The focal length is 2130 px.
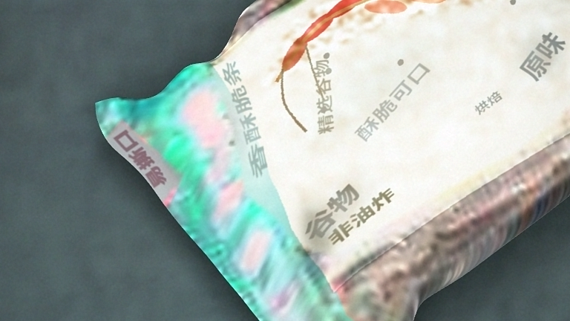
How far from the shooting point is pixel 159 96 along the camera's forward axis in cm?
88.7

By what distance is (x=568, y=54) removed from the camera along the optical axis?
2.835ft

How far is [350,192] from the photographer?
33.49 inches

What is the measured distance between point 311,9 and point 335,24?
0.045 feet

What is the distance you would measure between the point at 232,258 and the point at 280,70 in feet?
0.26

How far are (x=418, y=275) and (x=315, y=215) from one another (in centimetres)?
4.8

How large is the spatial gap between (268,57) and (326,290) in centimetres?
10.0

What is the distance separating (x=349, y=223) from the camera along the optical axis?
0.85 metres

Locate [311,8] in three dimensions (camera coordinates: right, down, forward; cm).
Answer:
(1.1, -6.3, 88.0)

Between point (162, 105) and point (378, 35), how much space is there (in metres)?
0.10

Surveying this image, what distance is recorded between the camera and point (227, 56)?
0.88 meters

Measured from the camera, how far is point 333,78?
0.86 meters

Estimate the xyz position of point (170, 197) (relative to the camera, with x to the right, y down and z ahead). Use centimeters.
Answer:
(-4.8, 1.5, 88.3)

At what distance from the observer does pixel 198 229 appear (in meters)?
0.88

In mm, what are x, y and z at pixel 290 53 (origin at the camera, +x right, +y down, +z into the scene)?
(2, -44, 872)

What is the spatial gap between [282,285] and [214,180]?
2.01 inches

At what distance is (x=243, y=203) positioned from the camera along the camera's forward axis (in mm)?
864

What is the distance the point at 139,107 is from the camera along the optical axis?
0.89 meters
